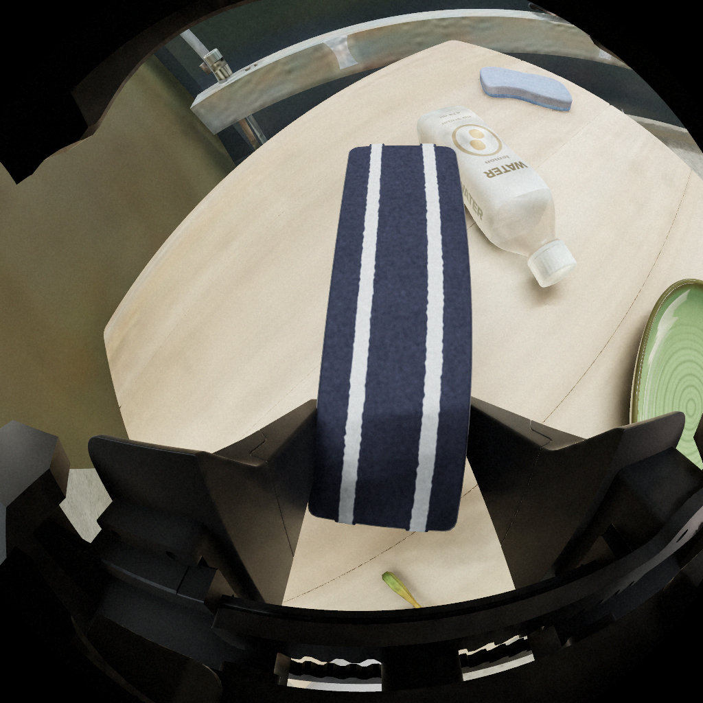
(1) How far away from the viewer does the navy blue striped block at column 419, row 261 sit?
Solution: The distance from the camera to the navy blue striped block at column 419, row 261 comes out to 98 mm.
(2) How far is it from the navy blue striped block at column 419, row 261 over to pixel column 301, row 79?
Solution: The vector from the navy blue striped block at column 419, row 261 to pixel column 301, row 79 has a length of 769 mm.
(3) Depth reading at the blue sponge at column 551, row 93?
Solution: The blue sponge at column 551, row 93 lies at roughly 195 mm from the camera.
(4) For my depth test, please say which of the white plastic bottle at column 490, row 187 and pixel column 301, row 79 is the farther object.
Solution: As for the white plastic bottle at column 490, row 187 and pixel column 301, row 79, the farther away is pixel column 301, row 79.
